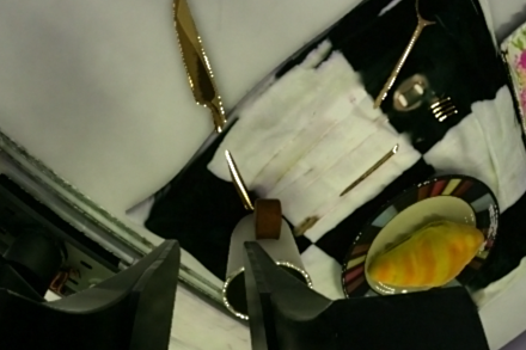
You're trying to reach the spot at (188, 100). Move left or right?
Left.
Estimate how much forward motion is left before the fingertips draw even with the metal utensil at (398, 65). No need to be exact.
About 17 cm.
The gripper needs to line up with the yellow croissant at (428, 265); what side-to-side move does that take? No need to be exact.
Right: 23 cm.
